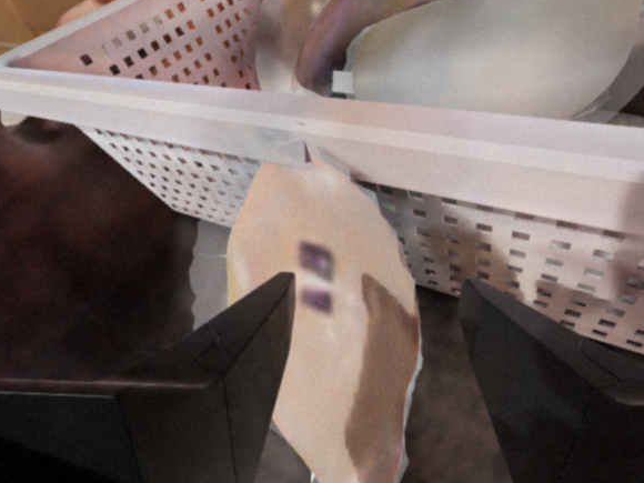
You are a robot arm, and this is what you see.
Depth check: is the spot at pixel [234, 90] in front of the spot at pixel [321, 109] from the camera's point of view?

No.

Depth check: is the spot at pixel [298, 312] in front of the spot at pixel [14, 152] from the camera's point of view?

Yes.

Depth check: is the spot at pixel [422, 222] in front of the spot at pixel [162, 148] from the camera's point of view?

Yes.

